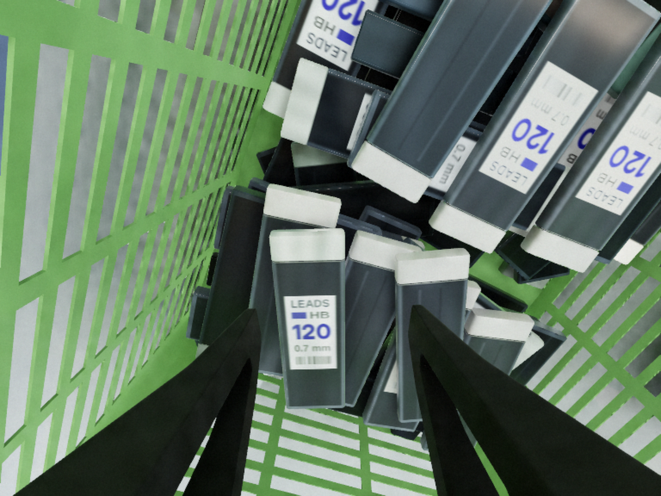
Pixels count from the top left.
- For the grey lead tube at 300,328, is its width over 14mm?
Options: Yes | No
- Yes
- I'm trying to figure out if the grey lead case at 620,159 or the green basket at 174,354 is closer to the camera. Which?
Options: the green basket | the grey lead case
- the grey lead case
- What's the distance to the grey refill case at 339,96 from the camera position?
Options: 66mm | 30mm | 144mm
- 144mm
